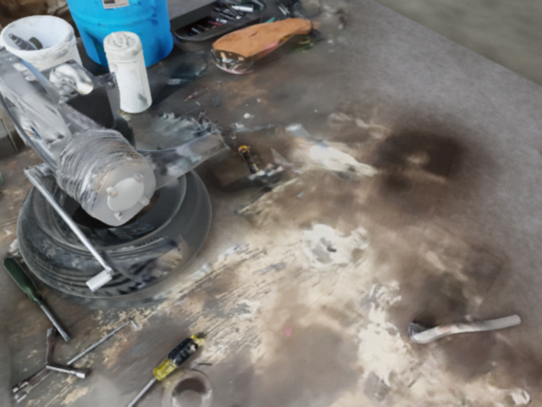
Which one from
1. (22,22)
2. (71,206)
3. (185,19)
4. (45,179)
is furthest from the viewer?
(185,19)

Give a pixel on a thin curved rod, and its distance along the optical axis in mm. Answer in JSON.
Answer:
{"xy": [423, 339], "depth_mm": 883}

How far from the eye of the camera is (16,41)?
1.111m

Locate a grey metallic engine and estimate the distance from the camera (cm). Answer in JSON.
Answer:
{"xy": [74, 151], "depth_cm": 71.5}

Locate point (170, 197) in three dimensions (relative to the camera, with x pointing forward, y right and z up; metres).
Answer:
(0.967, -0.222, 0.012)

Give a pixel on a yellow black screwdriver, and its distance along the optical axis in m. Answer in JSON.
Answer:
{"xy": [179, 354], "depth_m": 0.818}

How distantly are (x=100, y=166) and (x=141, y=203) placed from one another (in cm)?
12.1

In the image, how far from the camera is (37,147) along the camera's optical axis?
88.8cm

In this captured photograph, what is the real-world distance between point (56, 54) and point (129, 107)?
0.225m

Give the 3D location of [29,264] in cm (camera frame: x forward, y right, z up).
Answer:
(87.7, -48.4, -12.1)

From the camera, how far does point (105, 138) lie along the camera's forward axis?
2.413ft

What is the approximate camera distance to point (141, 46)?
1.170 m

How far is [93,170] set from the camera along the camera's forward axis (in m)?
0.695

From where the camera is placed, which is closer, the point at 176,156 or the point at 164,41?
the point at 176,156

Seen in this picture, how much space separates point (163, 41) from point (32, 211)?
792mm

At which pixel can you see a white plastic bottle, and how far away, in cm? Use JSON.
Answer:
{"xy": [127, 70], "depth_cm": 117.5}

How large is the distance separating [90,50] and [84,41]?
32 mm

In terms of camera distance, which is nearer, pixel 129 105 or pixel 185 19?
pixel 129 105

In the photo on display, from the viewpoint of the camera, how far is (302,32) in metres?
1.628

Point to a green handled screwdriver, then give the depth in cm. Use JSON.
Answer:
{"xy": [9, 265], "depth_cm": 92.9}

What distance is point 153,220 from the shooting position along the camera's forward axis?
917 millimetres

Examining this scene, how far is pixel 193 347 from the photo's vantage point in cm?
82.9
